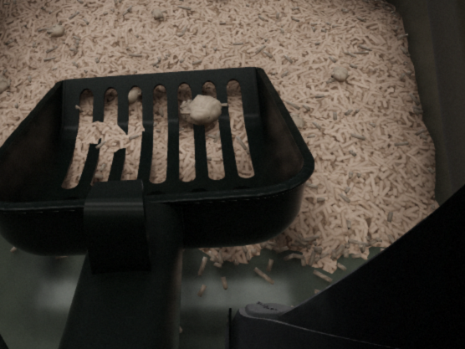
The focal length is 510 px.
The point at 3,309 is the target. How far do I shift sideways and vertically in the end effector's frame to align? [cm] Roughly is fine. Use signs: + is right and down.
(-5, 6)
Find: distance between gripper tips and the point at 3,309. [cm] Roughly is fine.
10
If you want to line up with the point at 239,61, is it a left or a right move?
right
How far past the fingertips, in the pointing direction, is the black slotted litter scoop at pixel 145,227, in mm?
16
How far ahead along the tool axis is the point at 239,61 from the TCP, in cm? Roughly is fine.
18
